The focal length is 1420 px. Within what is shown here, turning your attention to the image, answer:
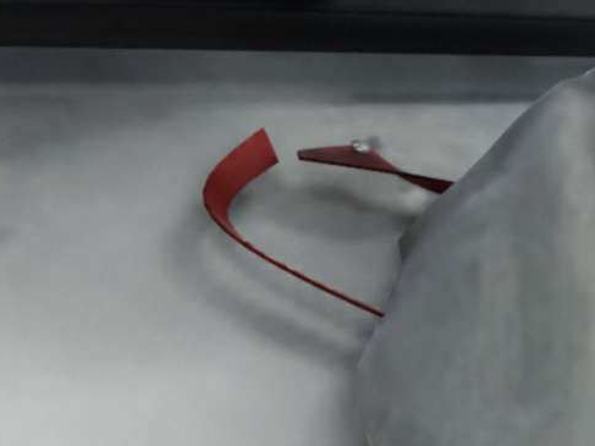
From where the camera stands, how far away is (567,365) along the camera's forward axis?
1.315 feet

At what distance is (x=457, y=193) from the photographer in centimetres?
52.8

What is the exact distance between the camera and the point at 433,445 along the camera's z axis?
391 millimetres

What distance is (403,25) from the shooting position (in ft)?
2.008

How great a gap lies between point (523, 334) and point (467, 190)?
0.115 m

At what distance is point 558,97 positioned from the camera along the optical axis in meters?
0.533

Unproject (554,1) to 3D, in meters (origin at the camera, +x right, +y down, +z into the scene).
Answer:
(0.119, -0.102, 0.656)

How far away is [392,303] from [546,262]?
0.065 meters

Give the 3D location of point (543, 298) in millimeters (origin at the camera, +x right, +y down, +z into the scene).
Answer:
(74, 23, 424)

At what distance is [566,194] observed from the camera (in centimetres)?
46.3

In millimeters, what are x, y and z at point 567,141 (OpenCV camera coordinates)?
(95, -29, 499)

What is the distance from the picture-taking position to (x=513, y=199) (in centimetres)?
47.9

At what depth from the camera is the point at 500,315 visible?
423mm

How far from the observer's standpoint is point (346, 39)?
60.4cm

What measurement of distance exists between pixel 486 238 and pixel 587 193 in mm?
39

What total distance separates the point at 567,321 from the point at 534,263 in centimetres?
3.0

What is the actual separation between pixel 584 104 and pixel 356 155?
8.8 cm
